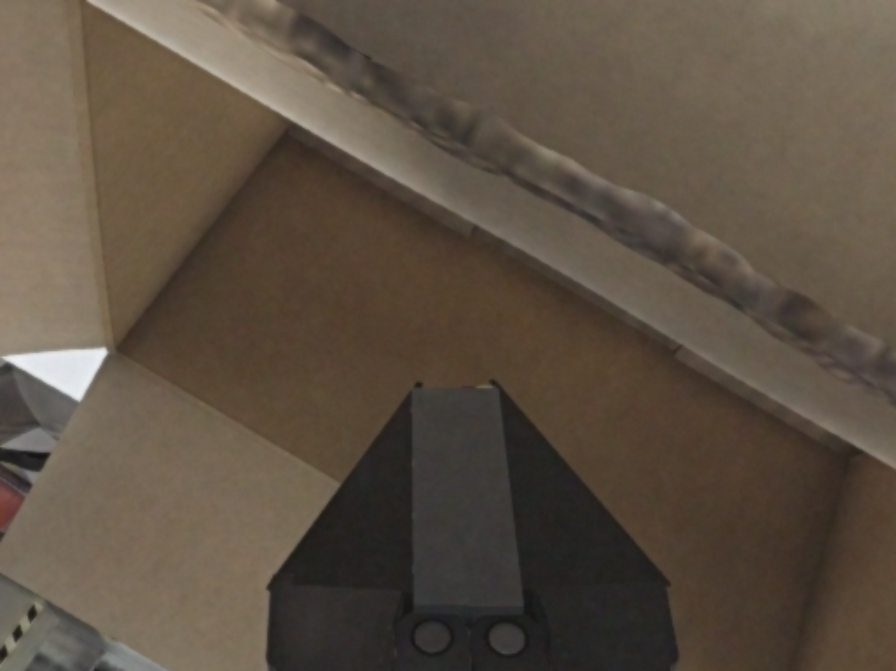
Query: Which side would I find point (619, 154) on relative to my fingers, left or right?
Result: Right
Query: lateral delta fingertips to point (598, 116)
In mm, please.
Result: Right by 24 millimeters
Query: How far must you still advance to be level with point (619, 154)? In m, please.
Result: 0.04 meters
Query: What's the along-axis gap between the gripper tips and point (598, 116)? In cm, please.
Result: 4 centimeters
